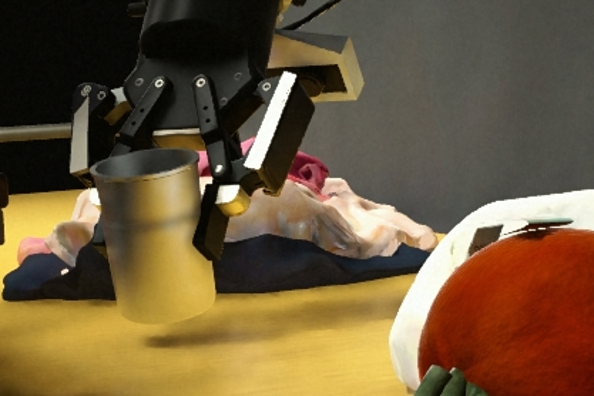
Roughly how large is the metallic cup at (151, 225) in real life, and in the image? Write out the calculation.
Physical span ≈ 9.8 cm
Edge pixels: (142, 149), (164, 323)
Apparent span = sqrt((164 - 142)^2 + (323 - 149)^2) = 175 px
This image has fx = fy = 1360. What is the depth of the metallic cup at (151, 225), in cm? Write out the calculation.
Depth = focal length * physical span / apparent span = 1360 * 9.8 / 175 = 76.2 cm
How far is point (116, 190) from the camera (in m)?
0.697
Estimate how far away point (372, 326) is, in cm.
73.3
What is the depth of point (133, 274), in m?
0.711
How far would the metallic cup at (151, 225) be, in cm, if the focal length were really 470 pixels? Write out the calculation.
Depth = focal length * physical span / apparent span = 470 * 9.8 / 175 = 26.3 cm
